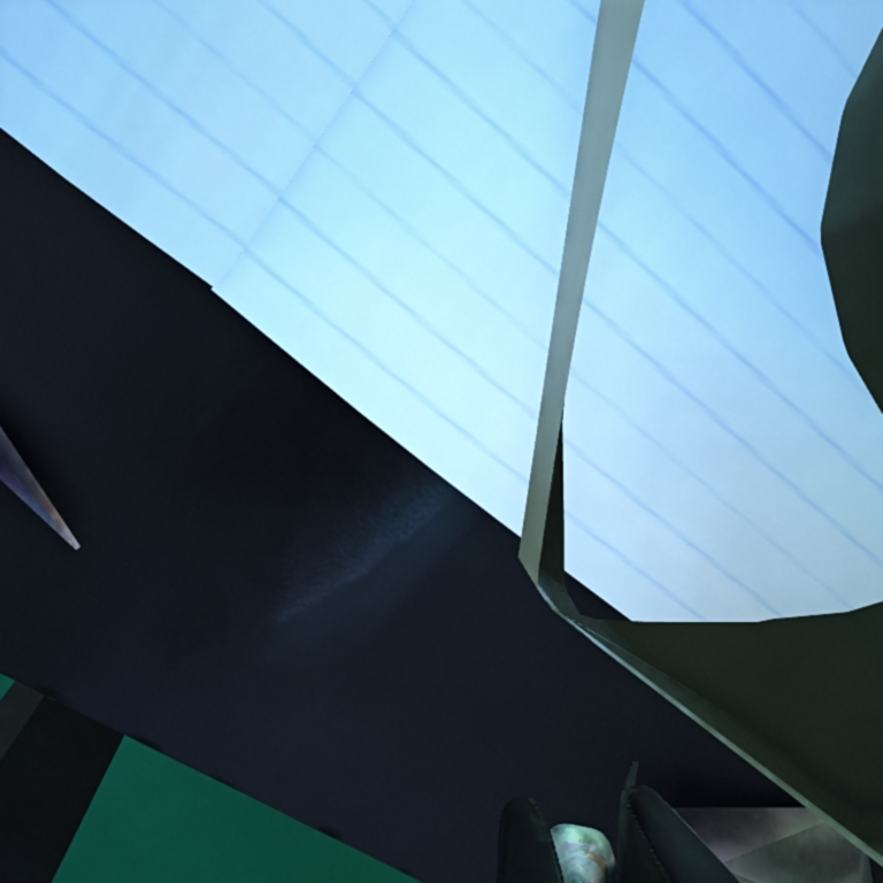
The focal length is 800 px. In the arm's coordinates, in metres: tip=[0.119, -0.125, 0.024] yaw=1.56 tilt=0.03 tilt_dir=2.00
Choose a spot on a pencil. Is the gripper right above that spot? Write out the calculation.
Pencil: pixel (23, 478)
Going straight down, the gripper lands at: (526, 603)
Gap right in the image: about -0.090 m
Gap up in the image: about 0.030 m
Image right, in the arm's axes = (cos(yaw), sin(yaw)) = (cos(1.56), sin(1.56)) = (0.011, 1.000)
Image up, in the arm's axes = (-sin(yaw), cos(yaw)) = (-1.000, 0.011)
Move = gap right * image right + gap up * image up = -0.090 * (0.011, 1.000) + 0.030 * (-1.000, 0.011) = (-0.031, -0.090) m
Goal = tip + move = (0.119, -0.125) + (-0.031, -0.090) = (0.088, -0.215) m
Distance to move = sqrt((-0.031)^2 + (-0.090)^2) = 0.095 m
Lined up (within 0.02 m)? 0.095 >= 0.02, so no
